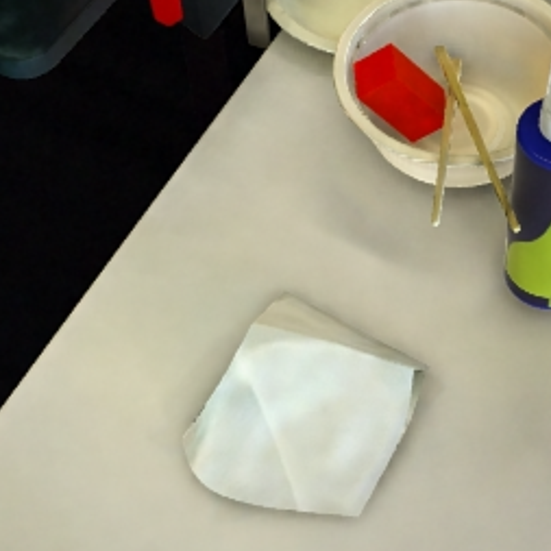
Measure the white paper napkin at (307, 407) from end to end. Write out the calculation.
Real span ≈ 11.8 cm
Edge pixels: (257, 504), (350, 326)
Apparent span = √((350 - 257)² + (504 - 326)²) = 201 px
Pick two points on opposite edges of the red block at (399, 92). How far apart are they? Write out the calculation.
Real span ≈ 4.0 cm
Edge pixels: (378, 117), (420, 69)
Apparent span = √((420 - 378)² + (117 - 69)²) = 64 px
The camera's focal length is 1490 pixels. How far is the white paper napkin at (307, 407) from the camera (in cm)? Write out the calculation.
Distance = focal length × real span / apparent span = 1490 × 11.8 / 201 = 87.5 cm
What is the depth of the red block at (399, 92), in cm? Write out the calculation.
Distance = focal length × real span / apparent span = 1490 × 4.0 / 64 = 93.1 cm
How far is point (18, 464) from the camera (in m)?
0.840
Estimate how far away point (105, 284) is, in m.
0.913
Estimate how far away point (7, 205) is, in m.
1.912
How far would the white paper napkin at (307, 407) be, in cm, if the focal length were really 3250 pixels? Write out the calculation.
Distance = focal length × real span / apparent span = 3250 × 11.8 / 201 = 190.8 cm
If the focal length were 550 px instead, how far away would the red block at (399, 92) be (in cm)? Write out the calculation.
Distance = focal length × real span / apparent span = 550 × 4.0 / 64 = 34.4 cm
